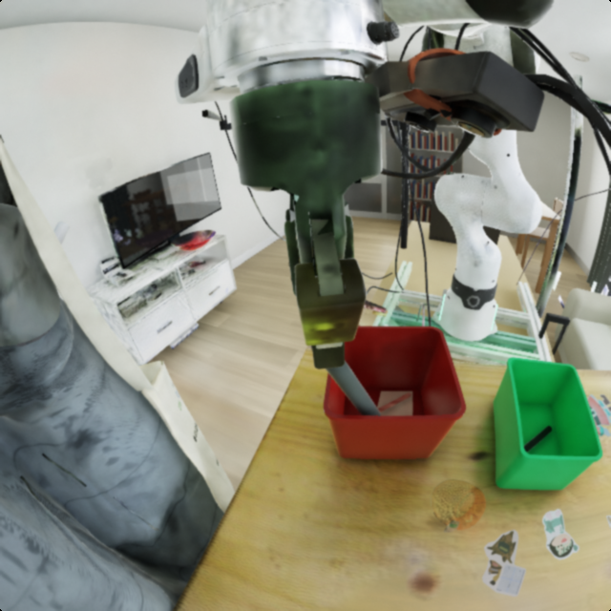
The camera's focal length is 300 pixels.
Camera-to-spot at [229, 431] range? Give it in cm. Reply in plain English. The spot at [229, 431] has a depth from the camera of 139.0 cm.
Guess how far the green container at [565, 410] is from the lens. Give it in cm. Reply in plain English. The green container at [565, 410] lies at roughly 25.1 cm from the camera.
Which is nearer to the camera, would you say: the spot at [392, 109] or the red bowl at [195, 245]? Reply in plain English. Of the red bowl at [195, 245] and the spot at [392, 109], the one nearer the lens is the spot at [392, 109].
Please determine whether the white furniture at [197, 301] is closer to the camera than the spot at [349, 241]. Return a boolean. false
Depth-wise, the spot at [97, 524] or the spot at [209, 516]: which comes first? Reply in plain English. Checking the spot at [97, 524] against the spot at [209, 516], the one with less depth is the spot at [97, 524].
